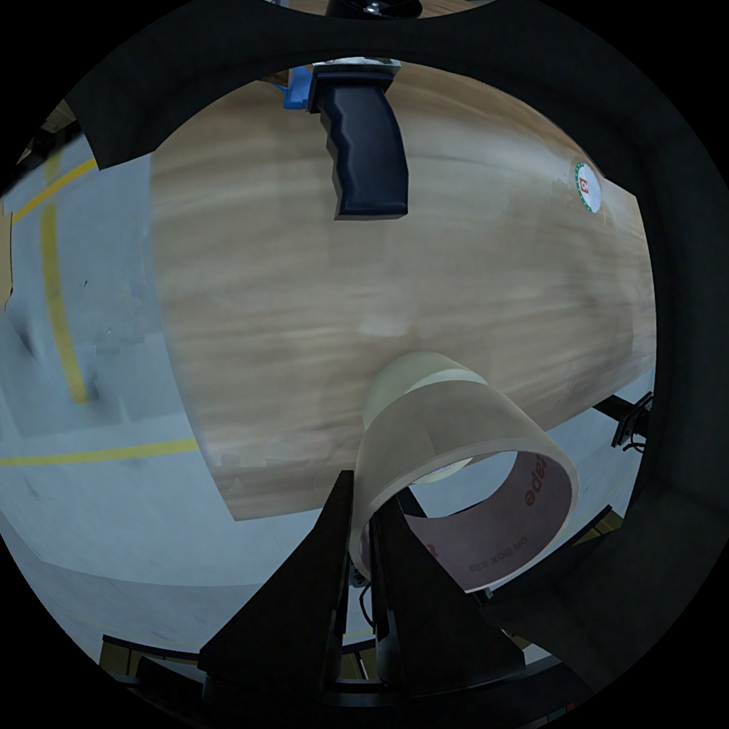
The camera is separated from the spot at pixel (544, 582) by 1 cm.
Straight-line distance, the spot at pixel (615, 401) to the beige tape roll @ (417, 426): 72 cm.
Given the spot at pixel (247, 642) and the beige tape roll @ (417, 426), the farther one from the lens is the beige tape roll @ (417, 426).
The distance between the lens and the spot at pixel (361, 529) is 7 cm.
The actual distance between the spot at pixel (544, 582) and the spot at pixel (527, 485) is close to 12 cm.
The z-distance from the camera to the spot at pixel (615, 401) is 48 cm.
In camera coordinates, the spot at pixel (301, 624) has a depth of 3 cm.
